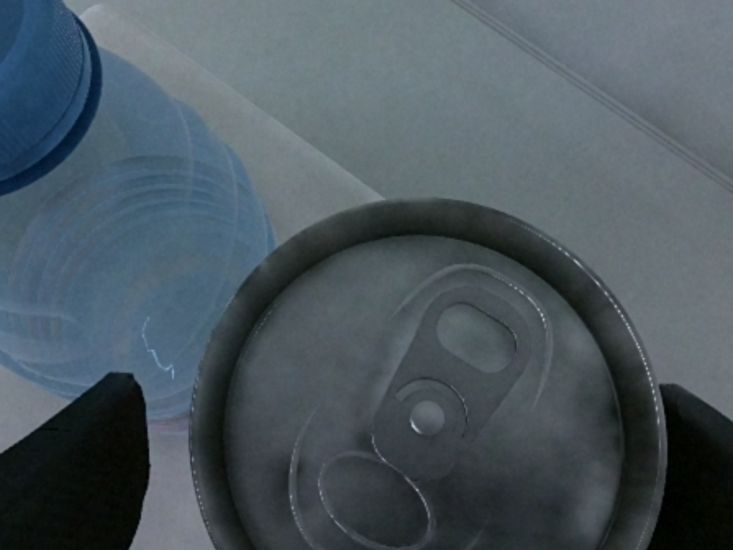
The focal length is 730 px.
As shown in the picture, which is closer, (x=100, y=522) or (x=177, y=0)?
(x=100, y=522)

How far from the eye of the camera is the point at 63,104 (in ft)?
0.295

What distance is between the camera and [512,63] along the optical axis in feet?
1.433

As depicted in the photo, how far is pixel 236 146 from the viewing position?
0.842 ft

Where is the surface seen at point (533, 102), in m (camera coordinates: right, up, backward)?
(0.099, 0.102, -0.429)

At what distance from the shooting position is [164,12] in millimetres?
443

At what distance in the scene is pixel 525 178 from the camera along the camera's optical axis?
1.359ft

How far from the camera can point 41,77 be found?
84 mm

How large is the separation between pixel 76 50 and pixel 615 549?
0.088 m

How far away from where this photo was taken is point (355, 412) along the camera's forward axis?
88mm

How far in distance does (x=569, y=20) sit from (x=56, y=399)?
324 millimetres

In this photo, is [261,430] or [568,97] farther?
[568,97]

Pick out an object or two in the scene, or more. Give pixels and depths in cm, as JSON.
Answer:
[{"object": "soda can", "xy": [405, 412], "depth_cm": 8.7}]

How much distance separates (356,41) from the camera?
1.441ft

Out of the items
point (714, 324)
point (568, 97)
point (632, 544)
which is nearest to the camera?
point (632, 544)

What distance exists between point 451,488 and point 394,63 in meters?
0.381

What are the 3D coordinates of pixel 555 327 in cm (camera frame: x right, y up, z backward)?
(2.4, -0.7, -9.2)

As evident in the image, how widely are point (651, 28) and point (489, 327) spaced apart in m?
0.331
